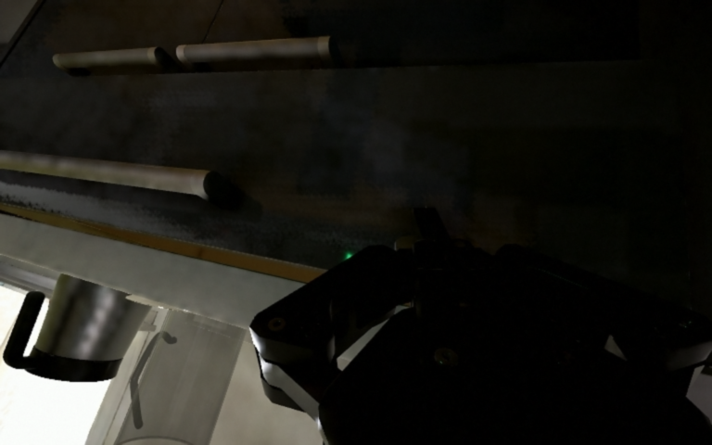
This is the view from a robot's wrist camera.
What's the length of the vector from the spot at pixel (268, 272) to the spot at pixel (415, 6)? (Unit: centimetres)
64.9 cm
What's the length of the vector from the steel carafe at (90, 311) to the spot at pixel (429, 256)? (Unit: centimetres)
63.2 cm
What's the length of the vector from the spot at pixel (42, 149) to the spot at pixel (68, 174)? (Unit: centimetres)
11.9 cm
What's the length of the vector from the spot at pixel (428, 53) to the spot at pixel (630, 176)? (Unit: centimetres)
18.4 cm
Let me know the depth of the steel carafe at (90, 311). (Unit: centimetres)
52.9 cm
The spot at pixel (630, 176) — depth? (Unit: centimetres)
15.7 cm
